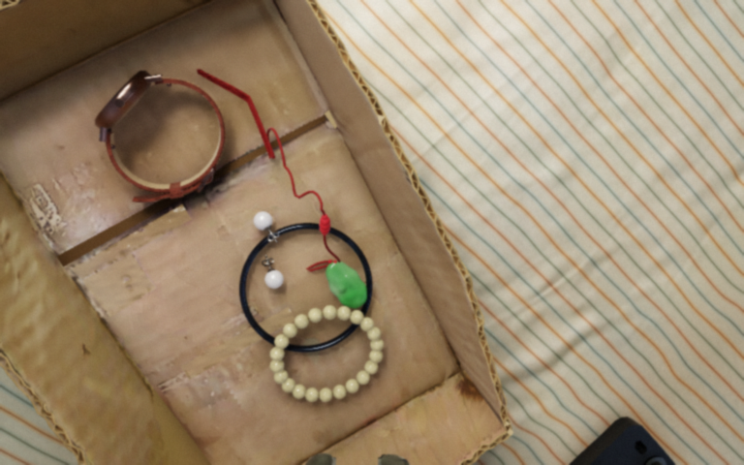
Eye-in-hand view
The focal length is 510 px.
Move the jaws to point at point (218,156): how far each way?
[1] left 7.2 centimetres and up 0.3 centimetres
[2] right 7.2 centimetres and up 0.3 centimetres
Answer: 1
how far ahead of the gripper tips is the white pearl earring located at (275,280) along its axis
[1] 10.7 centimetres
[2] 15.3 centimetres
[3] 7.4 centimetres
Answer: 2
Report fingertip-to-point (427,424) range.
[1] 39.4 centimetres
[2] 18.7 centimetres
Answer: 2
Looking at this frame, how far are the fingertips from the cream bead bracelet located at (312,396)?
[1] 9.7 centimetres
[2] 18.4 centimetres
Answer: 2
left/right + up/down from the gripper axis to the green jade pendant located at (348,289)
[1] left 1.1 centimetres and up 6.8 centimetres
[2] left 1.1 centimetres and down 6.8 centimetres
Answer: 2
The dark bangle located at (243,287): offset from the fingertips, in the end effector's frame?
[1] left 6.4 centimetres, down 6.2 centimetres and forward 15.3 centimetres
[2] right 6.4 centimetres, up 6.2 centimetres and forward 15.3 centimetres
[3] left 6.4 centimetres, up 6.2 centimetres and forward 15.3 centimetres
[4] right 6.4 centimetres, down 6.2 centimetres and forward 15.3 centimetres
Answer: 1
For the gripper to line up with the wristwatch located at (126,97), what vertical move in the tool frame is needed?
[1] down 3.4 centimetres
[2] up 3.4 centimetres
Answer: 2
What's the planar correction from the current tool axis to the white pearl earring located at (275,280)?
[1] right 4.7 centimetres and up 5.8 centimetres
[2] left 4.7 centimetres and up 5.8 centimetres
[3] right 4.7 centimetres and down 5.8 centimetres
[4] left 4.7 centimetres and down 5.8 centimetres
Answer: 4
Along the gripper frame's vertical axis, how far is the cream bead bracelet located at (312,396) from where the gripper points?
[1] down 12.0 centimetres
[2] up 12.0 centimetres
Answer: 1
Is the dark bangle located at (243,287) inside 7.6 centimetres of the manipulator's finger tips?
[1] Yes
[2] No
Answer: 2
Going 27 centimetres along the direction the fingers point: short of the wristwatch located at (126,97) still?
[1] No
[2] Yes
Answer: 1
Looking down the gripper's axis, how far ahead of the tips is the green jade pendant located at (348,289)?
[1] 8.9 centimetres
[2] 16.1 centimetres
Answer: 2
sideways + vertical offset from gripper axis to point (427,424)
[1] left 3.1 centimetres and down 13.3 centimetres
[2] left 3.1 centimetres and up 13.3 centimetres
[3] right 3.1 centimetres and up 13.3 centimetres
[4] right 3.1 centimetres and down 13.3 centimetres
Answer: 4
